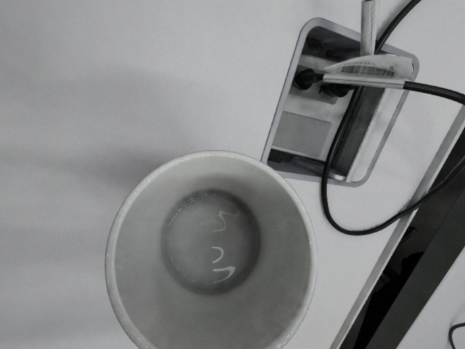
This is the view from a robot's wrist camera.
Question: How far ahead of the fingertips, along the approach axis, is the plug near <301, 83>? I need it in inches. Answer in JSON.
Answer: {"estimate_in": 4.8}

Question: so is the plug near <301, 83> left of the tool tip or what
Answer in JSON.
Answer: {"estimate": false}

